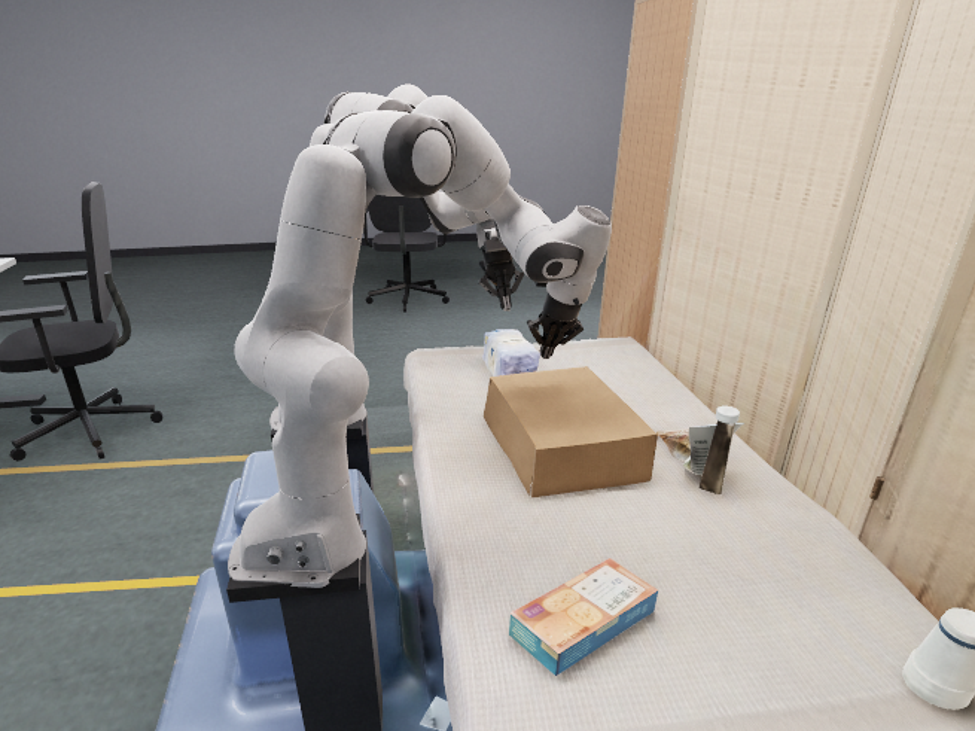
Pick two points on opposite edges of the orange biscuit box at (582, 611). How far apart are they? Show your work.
Physical span ≈ 10.1 cm
Edge pixels: (564, 583), (604, 644)
Apparent span = sqrt((604 - 564)^2 + (644 - 583)^2) = 73 px
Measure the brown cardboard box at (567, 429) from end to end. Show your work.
Physical span ≈ 31.8 cm
Edge pixels: (496, 439), (643, 420)
Apparent span = sqrt((643 - 496)^2 + (439 - 420)^2) = 148 px
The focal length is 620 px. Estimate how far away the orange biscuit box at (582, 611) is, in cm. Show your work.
Depth = focal length * physical span / apparent span = 620 * 10.1 / 73 = 85.8 cm
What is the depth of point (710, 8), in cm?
147.7
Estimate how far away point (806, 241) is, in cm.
143.0
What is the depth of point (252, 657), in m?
1.287
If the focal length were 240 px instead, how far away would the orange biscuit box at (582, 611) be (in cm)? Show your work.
Depth = focal length * physical span / apparent span = 240 * 10.1 / 73 = 33.2 cm
